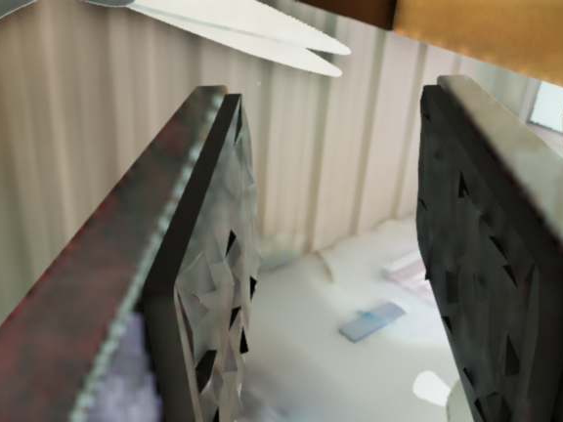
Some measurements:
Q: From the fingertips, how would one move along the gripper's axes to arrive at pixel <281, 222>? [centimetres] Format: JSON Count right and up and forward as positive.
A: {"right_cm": -2, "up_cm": -9, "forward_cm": 15}
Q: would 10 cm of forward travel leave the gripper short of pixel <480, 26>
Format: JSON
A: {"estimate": true}
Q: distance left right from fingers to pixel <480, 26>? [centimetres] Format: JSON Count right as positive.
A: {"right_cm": 6}
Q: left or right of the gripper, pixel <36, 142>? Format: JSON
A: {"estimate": "left"}
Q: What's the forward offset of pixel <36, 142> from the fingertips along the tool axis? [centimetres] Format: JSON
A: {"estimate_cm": 9}
